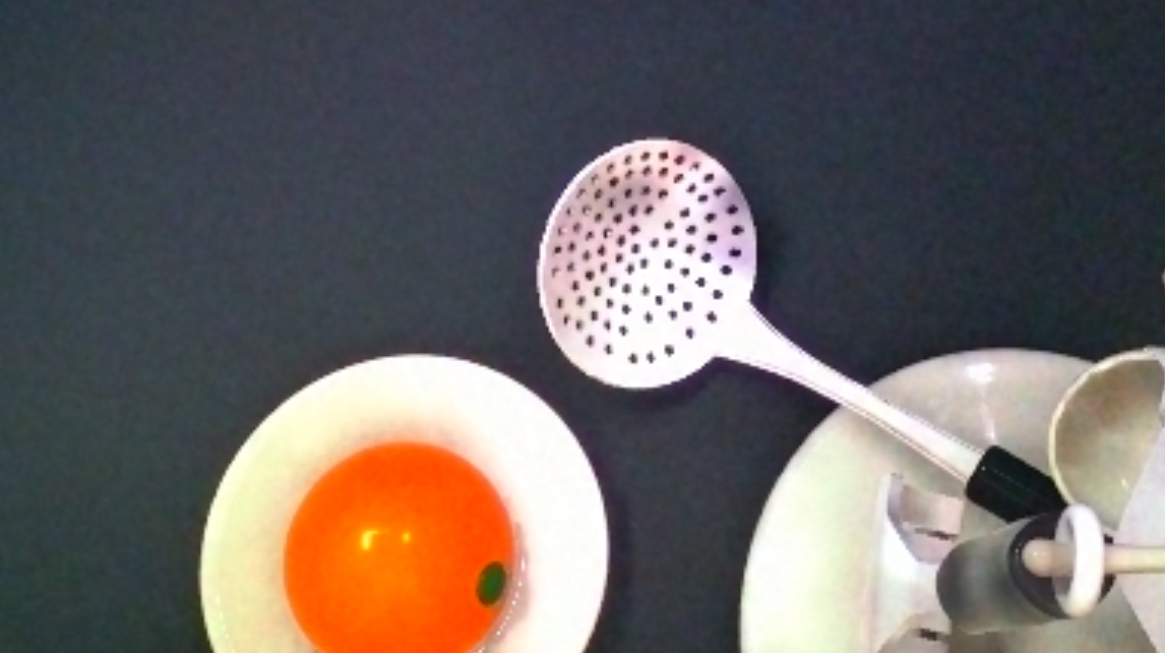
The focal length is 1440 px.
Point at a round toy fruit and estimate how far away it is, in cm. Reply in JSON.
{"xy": [425, 532], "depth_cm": 33.7}
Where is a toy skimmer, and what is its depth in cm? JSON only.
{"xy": [736, 337], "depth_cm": 37.3}
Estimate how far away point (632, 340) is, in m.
0.369
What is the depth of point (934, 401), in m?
0.363
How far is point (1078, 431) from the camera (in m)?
0.338
